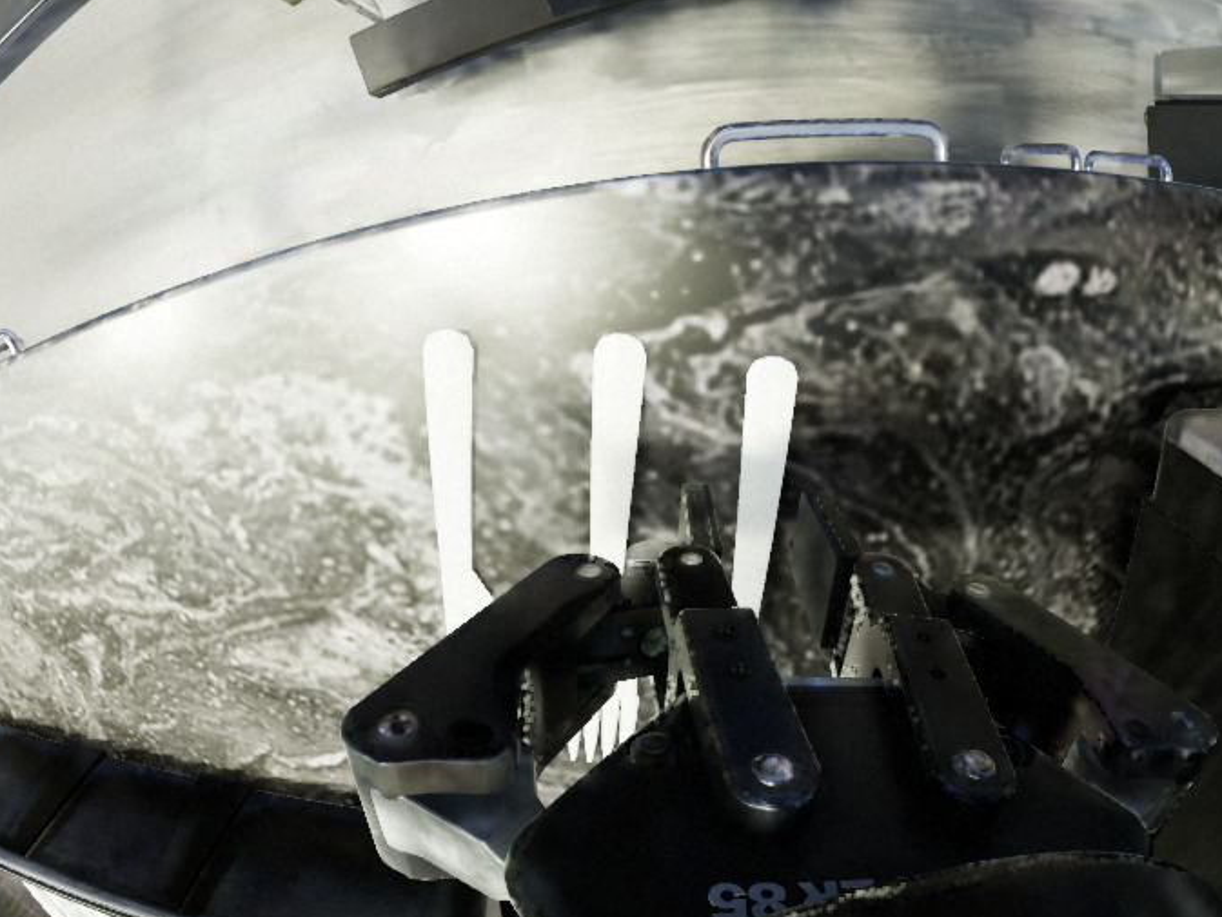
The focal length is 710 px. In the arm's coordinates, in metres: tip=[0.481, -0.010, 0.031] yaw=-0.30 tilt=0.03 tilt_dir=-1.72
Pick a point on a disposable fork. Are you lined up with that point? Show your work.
Disposable fork: pixel (759, 411)
Going straight down, the gripper lands at: (744, 504)
Error right in the picture ≈ 0.002 m
Error up in the picture ≈ 0.025 m
Picture right, in the arm's axes = (cos(yaw), sin(yaw)) = (cos(-0.30), sin(-0.30)) = (0.955, -0.296)
Picture up, in the arm's axes = (-sin(yaw), cos(yaw)) = (0.296, 0.955)
Move = error right * picture right + error up * picture up = 0.002 * (0.955, -0.296) + 0.025 * (0.296, 0.955) = (0.009, 0.023) m
New position = tip + move = (0.481, -0.010) + (0.009, 0.023) = (0.490, 0.013) m
Distance to move = sqrt(0.009^2 + 0.023^2) = 0.025 m
Lined up (within 0.02 m)? 0.025 >= 0.02, so no
